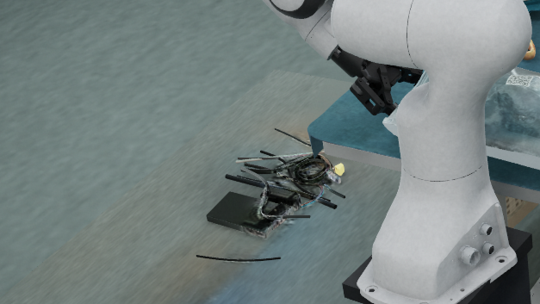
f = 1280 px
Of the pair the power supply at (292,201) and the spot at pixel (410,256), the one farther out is the power supply at (292,201).
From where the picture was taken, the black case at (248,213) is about 10.5 feet away.
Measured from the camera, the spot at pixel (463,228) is 5.3 feet away.
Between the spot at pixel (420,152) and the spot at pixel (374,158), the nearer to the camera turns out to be the spot at pixel (420,152).
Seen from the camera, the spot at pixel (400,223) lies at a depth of 5.4 feet.
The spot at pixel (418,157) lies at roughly 5.3 feet from the camera.
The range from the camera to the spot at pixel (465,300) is 5.3 feet.
